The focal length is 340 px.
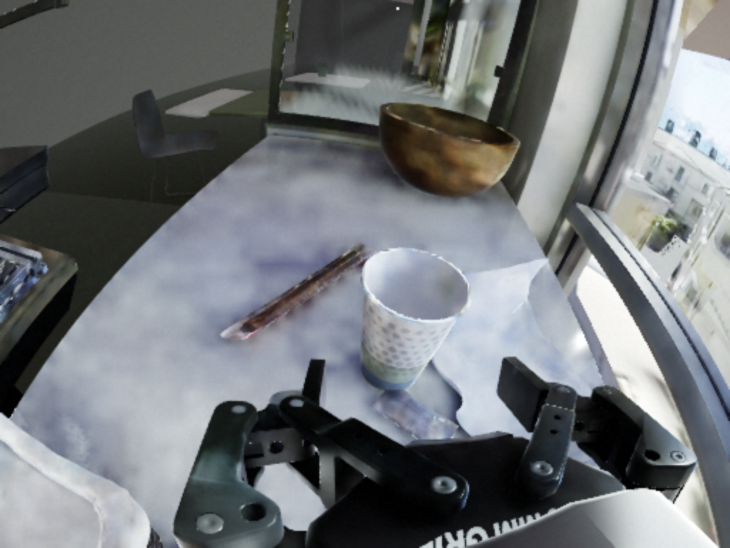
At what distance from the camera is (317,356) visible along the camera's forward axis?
0.33 m

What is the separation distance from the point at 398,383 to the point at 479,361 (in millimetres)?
109

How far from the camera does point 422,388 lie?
0.31 metres

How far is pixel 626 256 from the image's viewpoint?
0.50m

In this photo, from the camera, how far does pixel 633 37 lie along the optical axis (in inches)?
16.09

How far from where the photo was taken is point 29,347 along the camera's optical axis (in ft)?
1.08

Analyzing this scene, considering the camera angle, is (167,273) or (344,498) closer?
(344,498)

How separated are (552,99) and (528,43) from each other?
263mm

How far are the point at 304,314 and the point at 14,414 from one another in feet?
1.16

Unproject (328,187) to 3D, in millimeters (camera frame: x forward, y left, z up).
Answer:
(635, 70, 167)

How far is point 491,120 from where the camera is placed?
0.82m

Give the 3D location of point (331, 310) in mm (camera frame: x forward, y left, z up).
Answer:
(382, 38, -41)

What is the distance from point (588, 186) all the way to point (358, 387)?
680 millimetres

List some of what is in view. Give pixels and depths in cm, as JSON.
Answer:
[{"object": "chair", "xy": [208, 147], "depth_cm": 170.7}, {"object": "small flat packet", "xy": [412, 410], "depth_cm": 28.5}, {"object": "paper cup", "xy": [405, 338], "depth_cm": 24.3}, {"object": "brown wrapped stick", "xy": [298, 290], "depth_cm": 37.9}, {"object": "large wooden bowl", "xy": [424, 159], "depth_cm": 57.9}]

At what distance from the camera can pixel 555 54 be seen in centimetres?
54.2

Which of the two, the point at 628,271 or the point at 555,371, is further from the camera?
the point at 628,271

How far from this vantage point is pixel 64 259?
41.6cm

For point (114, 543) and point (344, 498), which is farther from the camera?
point (114, 543)
